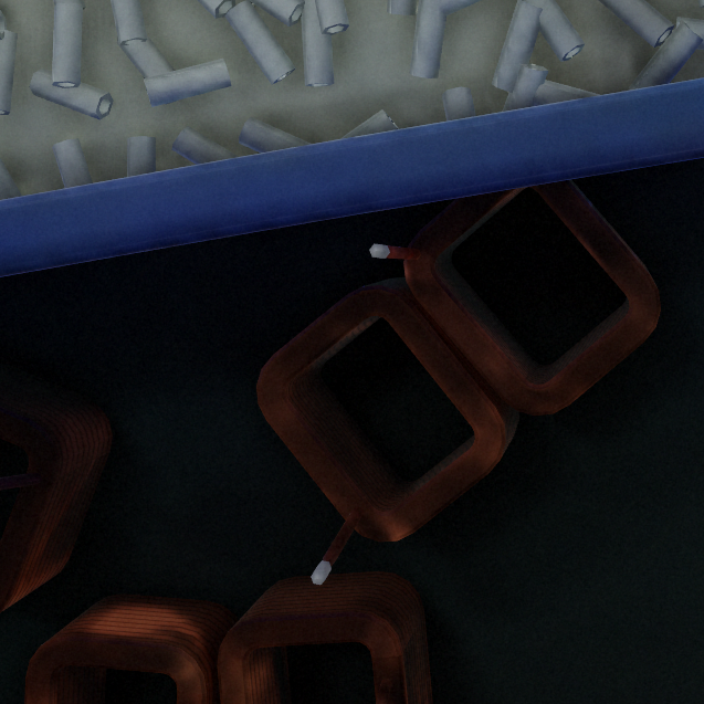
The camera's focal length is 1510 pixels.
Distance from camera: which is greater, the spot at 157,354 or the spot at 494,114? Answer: the spot at 157,354
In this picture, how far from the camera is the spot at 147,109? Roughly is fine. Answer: 0.19 metres
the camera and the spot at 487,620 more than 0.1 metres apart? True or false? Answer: true
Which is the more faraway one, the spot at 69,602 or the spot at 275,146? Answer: the spot at 69,602
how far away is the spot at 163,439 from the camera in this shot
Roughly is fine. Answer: 0.23 metres
